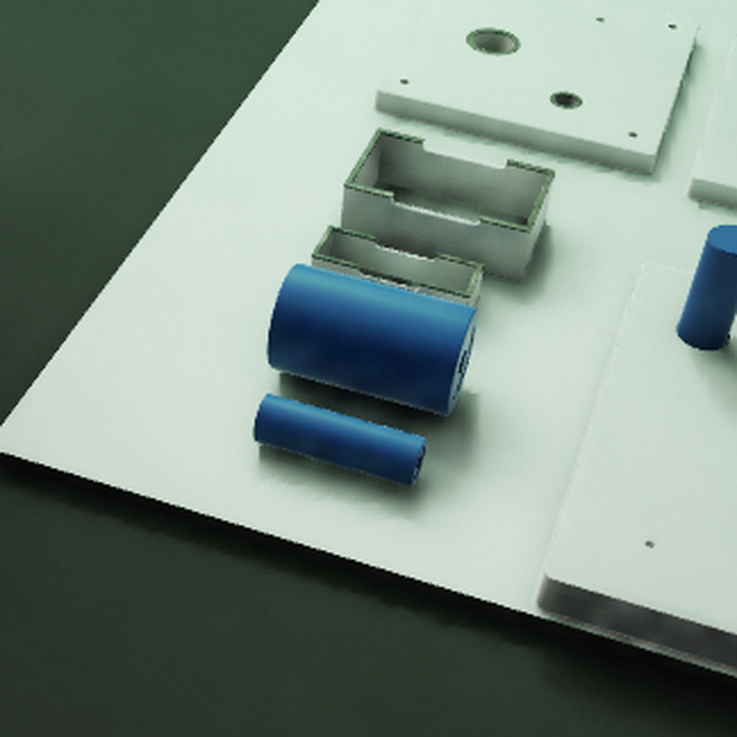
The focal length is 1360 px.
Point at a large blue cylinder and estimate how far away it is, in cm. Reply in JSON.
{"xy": [312, 344], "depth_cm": 40.7}
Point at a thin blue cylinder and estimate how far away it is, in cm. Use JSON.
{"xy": [328, 426], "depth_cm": 39.5}
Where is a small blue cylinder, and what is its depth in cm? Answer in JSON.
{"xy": [717, 262], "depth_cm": 40.4}
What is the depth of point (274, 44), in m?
0.58
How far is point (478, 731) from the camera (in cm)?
35.3
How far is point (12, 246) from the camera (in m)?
0.48
